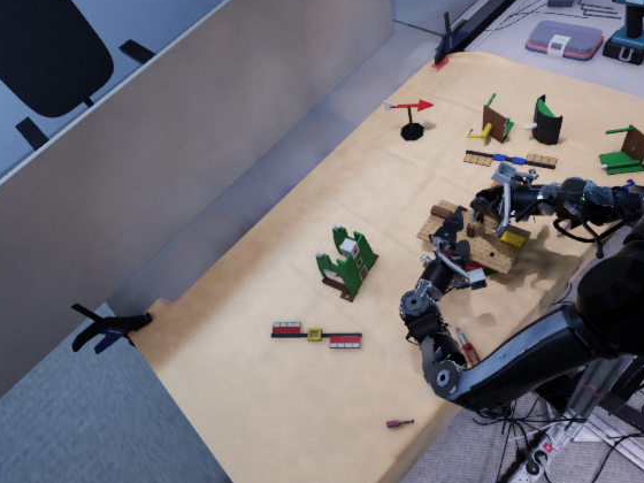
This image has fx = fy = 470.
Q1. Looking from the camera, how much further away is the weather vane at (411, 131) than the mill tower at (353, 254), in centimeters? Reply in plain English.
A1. Close to 32 cm.

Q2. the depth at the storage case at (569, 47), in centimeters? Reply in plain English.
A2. Close to 134 cm.

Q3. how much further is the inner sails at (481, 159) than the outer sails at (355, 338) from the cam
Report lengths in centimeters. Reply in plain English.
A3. Estimated 19 cm.

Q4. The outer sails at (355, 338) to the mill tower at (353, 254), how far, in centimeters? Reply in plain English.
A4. Straight line: 19 cm.

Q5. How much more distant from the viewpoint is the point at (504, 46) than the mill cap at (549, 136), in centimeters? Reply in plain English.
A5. The gap is 26 cm.

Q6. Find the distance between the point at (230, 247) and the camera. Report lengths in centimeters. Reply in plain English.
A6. Somewhere near 131 cm.

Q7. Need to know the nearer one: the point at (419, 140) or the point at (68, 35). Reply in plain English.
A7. I'd say the point at (419, 140).

